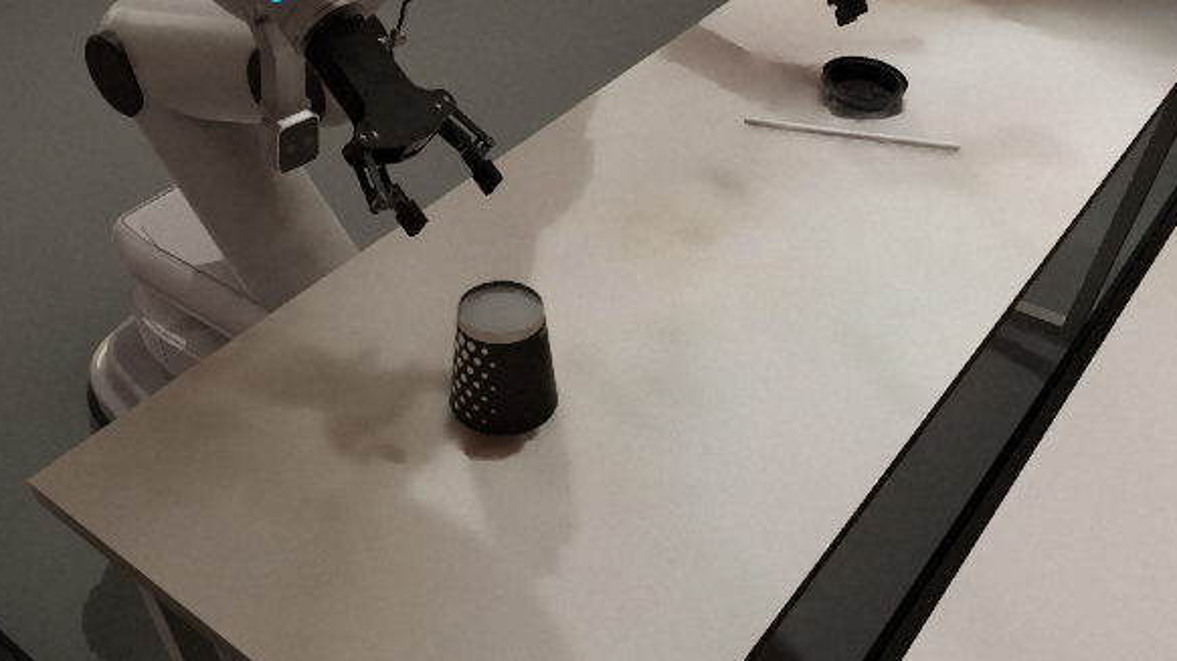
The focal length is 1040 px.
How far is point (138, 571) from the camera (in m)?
0.714
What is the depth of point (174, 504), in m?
0.754
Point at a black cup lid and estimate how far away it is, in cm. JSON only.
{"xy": [872, 73], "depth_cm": 113.5}
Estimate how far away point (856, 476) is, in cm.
75.0
